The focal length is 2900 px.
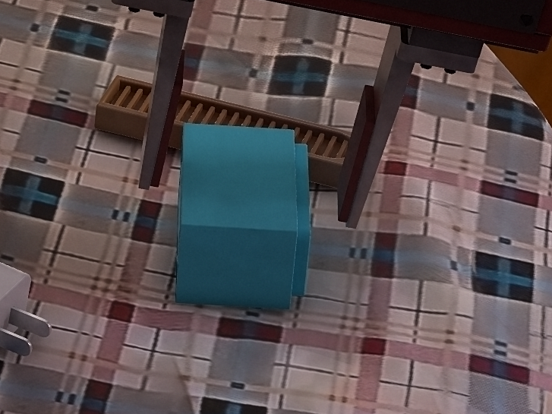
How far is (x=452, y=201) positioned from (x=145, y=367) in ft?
0.510

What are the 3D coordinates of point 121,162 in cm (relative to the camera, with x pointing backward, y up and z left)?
(-103.6, 1.6, 5.5)

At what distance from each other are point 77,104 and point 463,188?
14.4cm

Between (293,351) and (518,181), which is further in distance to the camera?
(518,181)

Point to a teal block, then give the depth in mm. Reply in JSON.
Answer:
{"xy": [219, 254], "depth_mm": 958}

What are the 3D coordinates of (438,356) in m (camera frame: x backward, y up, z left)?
(-0.957, -0.049, -0.054)

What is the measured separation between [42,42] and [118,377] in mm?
206

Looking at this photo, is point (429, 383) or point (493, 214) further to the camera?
point (493, 214)

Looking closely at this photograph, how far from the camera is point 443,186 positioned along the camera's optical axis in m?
1.044

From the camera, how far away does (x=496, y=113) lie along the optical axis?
1.099 metres

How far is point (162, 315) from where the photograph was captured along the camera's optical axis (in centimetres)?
96.3

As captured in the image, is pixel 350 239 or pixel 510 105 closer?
pixel 350 239

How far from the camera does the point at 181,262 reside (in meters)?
0.959

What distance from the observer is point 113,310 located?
96.1 cm

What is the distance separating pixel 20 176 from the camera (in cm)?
101.6

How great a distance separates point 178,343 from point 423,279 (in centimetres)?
9.5

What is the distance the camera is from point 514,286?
1.001m

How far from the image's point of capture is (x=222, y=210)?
0.960 m
